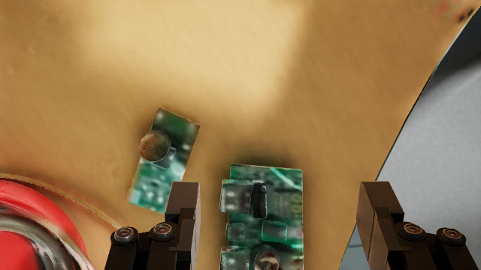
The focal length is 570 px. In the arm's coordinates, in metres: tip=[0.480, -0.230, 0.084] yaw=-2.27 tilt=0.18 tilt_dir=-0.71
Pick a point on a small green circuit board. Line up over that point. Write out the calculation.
Small green circuit board: pixel (163, 136)
Spot straight below the gripper: (267, 132)
Offset right in the image ≈ -0.045 m
Offset up in the image ≈ 0.000 m
Image right, in the arm's axes = (cos(yaw), sin(yaw)) = (cos(-2.27), sin(-2.27)) = (-0.644, -0.765)
Image up, in the arm's axes = (-sin(yaw), cos(yaw)) = (0.765, -0.644)
Move = offset right × image right + offset up × image up = -0.045 × (-0.644, -0.765) + 0.000 × (0.765, -0.644) = (0.029, 0.034) m
Target = tip + move = (0.480, -0.230) + (0.029, 0.034) = (0.509, -0.196) m
Distance to move = √(0.029² + 0.034²) = 0.045 m
Lined up to begin with (within 0.02 m)? 0.045 ≥ 0.02, so no
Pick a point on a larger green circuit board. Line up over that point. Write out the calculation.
Larger green circuit board: pixel (251, 246)
Spot straight below the gripper: (267, 132)
Offset right in the image ≈ -0.007 m
Offset up in the image ≈ -0.050 m
Image right, in the arm's axes = (cos(yaw), sin(yaw)) = (cos(-2.27), sin(-2.27)) = (-0.644, -0.765)
Image up, in the arm's axes = (-sin(yaw), cos(yaw)) = (0.765, -0.644)
Move = offset right × image right + offset up × image up = -0.007 × (-0.644, -0.765) + (-0.050) × (0.765, -0.644) = (-0.034, 0.038) m
Target = tip + move = (0.480, -0.230) + (-0.034, 0.038) = (0.446, -0.192) m
Distance to move = √((-0.034)² + 0.038²) = 0.051 m
Lined up to begin with (within 0.02 m)? 0.051 ≥ 0.02, so no
